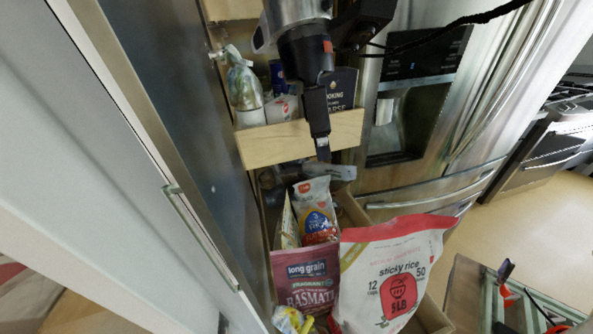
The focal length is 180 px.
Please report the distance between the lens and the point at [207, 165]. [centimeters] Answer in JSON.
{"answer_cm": 25.1}
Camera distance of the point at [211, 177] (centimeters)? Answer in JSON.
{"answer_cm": 25.7}
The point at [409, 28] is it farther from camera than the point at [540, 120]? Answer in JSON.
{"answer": false}
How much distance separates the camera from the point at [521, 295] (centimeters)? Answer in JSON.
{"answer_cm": 50.0}
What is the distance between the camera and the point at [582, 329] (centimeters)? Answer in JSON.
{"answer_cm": 27.5}
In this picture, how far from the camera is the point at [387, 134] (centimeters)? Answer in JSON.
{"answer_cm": 73.8}
